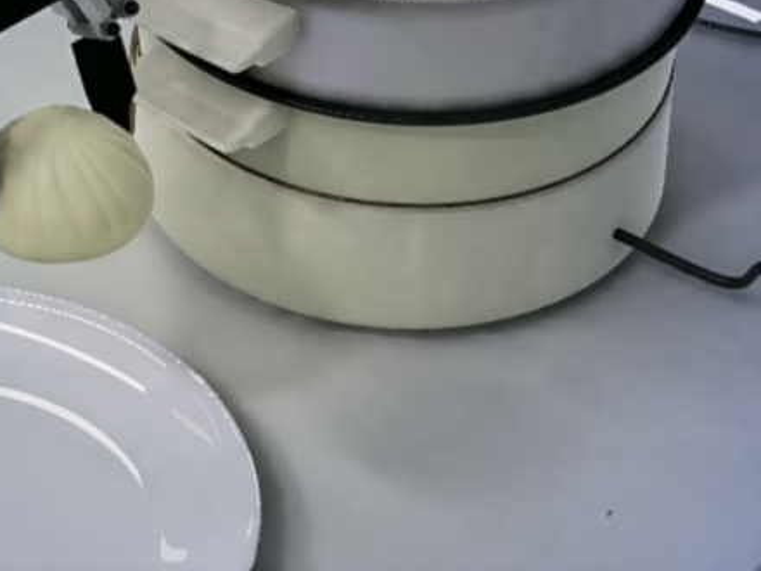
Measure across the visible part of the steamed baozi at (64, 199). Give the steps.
True size ~ 6.8 cm
Endpoints: (48, 264), (87, 109)
Size in the image = sqrt((87 - 48)**2 + (264 - 109)**2) = 160 px
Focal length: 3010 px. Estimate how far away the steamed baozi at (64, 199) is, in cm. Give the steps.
Distance from the camera = focal length * true size / size in the image = 3010 * 6.8 / 160 = 127.9 cm
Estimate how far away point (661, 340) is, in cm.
149.8
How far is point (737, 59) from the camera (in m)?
1.680
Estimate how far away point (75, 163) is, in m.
1.259
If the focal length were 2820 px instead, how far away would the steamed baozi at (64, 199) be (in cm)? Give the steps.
Distance from the camera = focal length * true size / size in the image = 2820 * 6.8 / 160 = 119.8 cm
